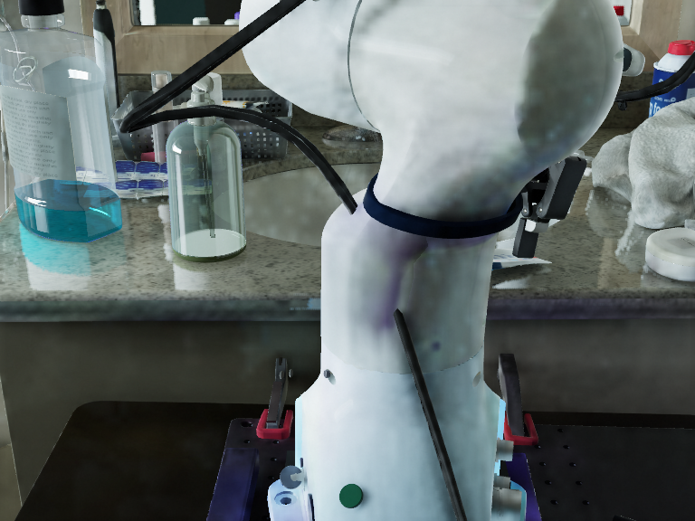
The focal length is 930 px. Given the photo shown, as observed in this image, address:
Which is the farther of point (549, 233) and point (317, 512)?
point (549, 233)

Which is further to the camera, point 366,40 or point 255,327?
point 255,327

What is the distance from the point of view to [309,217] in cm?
127.9

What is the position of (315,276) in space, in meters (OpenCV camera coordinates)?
(-0.031, 0.015, 0.887)

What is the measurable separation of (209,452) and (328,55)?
0.41 m

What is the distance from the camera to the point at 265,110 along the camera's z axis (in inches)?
52.47

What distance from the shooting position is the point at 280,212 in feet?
4.12

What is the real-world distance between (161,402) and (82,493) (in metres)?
0.14

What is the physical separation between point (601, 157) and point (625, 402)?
0.31m

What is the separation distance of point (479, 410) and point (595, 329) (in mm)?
334

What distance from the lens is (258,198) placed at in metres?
1.22

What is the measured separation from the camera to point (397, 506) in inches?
22.10

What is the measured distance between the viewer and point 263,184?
4.019 ft

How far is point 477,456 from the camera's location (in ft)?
1.94

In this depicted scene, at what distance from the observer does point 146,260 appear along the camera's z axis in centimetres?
92.1

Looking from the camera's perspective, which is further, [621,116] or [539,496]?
[621,116]

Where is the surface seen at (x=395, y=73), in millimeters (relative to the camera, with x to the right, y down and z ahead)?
(26, -99, 496)
